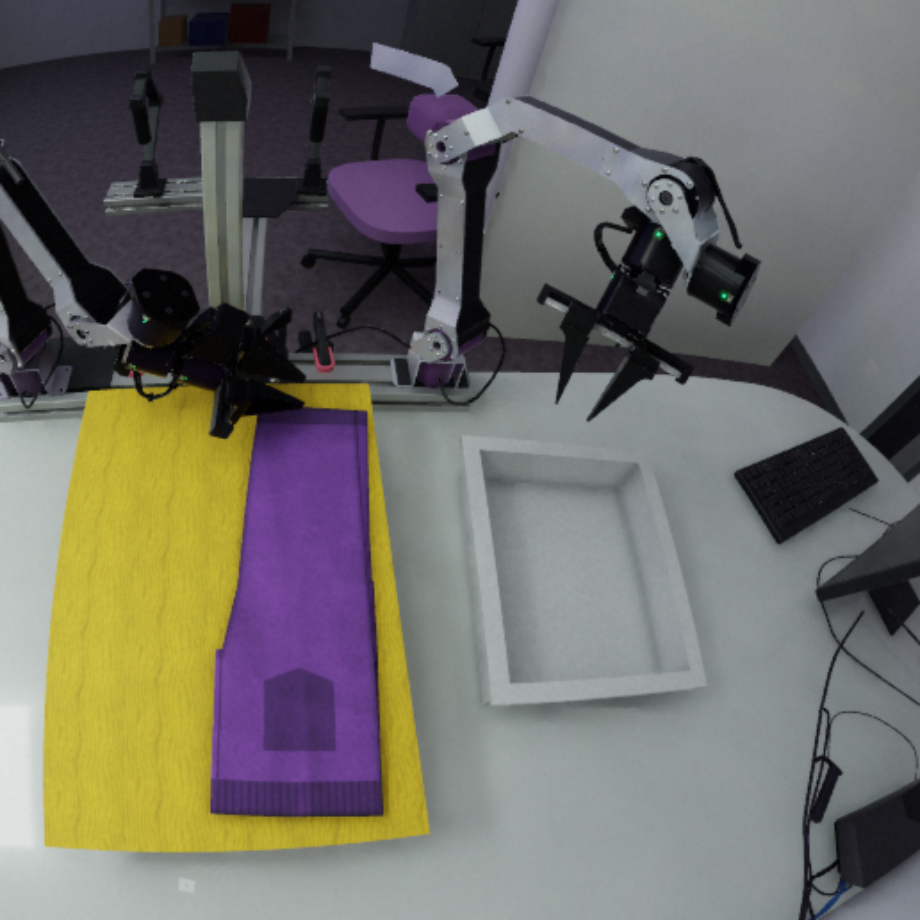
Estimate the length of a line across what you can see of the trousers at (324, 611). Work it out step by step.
Actual size ≈ 14.4 cm
Endpoints: (230, 611), (375, 611)
Apparent size = 375 - 230 = 145 px
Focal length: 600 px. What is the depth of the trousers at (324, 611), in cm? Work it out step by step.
Distance from the camera = focal length * actual size / apparent size = 600 * 14.4 / 145 = 59.6 cm
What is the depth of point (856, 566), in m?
0.775
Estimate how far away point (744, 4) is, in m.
0.971
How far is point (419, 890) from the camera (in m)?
0.549
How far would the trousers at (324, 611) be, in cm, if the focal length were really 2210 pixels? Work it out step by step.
Distance from the camera = focal length * actual size / apparent size = 2210 * 14.4 / 145 = 219.5 cm
